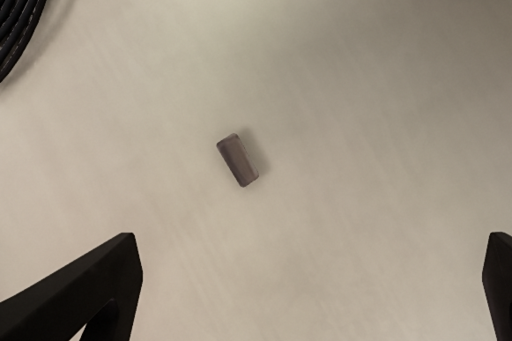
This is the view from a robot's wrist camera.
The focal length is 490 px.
Measured from the fingertips in the gripper frame, the spot at [174, 315] lies 1.9 inches left, 2.7 inches down and 1.7 inches forward.
Measured from the fingertips in the gripper frame, the spot at [272, 88] lies 0.6 inches left, 0.1 inches up and 3.6 inches forward.
Relative to the end effector, the small brown block falls on the left.
